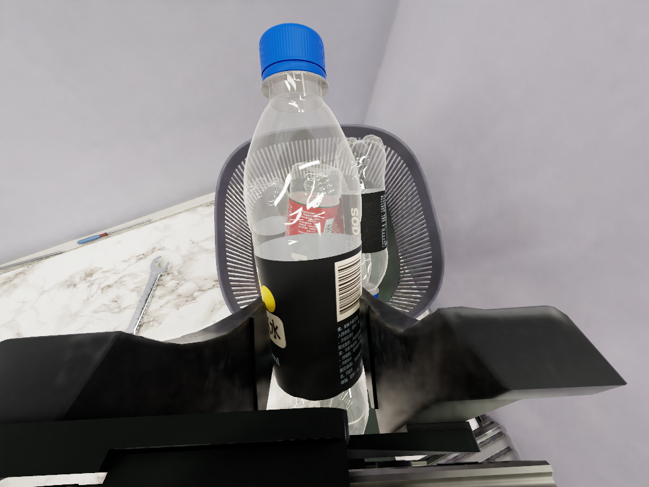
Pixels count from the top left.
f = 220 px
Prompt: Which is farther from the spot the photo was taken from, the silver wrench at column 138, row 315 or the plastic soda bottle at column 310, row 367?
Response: silver wrench

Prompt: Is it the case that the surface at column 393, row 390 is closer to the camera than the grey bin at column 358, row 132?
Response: yes

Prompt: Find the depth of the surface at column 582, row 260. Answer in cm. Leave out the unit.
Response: 22.0

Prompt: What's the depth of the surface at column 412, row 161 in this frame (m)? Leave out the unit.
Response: 0.268

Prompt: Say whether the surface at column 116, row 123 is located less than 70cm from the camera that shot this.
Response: yes

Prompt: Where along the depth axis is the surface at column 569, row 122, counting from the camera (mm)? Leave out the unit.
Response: 192

